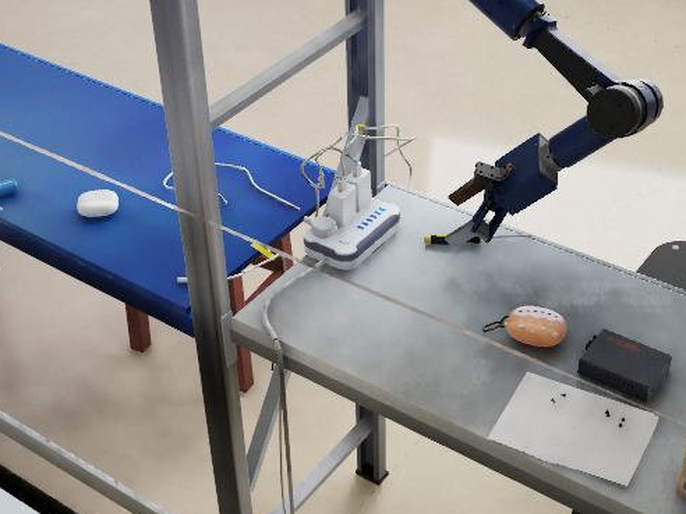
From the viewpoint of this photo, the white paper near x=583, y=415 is 1.43 m away.
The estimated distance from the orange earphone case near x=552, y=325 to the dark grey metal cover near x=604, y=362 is 0.09 m.
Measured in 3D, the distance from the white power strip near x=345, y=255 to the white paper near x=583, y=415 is 0.42 m.
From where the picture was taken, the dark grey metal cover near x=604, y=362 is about 1.47 m away.
